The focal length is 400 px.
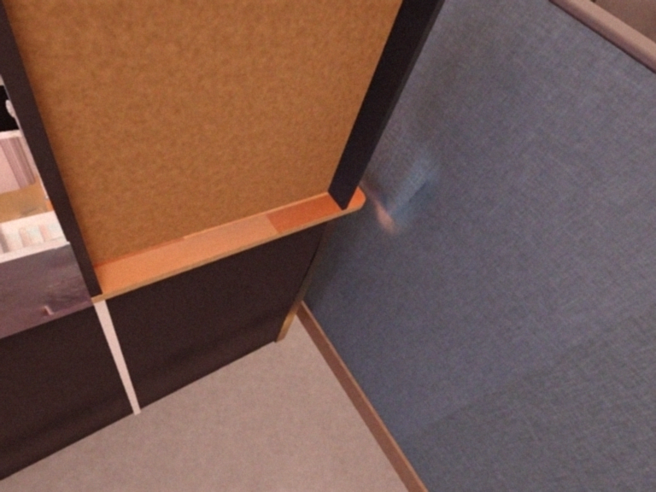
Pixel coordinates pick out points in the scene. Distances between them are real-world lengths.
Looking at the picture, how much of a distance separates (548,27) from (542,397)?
1.493 feet

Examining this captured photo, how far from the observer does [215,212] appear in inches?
19.12

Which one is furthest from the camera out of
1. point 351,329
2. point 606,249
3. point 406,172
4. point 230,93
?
point 351,329

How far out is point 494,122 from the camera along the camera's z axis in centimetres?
48.7

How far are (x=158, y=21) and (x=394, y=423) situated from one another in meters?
0.804

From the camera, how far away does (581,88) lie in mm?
407

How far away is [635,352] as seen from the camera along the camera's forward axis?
436 millimetres

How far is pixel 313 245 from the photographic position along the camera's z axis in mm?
649

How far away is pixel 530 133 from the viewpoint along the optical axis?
0.458m

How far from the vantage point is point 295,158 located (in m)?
0.493

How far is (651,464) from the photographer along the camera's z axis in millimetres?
456

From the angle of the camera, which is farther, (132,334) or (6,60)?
(132,334)

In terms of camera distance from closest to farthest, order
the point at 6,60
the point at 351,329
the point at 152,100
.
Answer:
1. the point at 6,60
2. the point at 152,100
3. the point at 351,329

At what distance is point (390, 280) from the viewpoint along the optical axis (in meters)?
0.714

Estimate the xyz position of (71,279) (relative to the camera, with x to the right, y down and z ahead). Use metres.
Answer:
(-0.238, 0.031, 0.370)

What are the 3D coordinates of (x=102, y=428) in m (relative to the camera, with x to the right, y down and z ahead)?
(-0.424, 0.343, 0.749)

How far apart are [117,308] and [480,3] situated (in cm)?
55.3

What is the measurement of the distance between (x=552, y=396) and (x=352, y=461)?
488mm

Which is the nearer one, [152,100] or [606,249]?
[152,100]

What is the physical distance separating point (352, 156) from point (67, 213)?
0.335 metres

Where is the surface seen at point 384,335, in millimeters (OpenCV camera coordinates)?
(110, 173, 772)

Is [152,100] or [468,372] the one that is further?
[468,372]

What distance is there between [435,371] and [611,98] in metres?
0.480
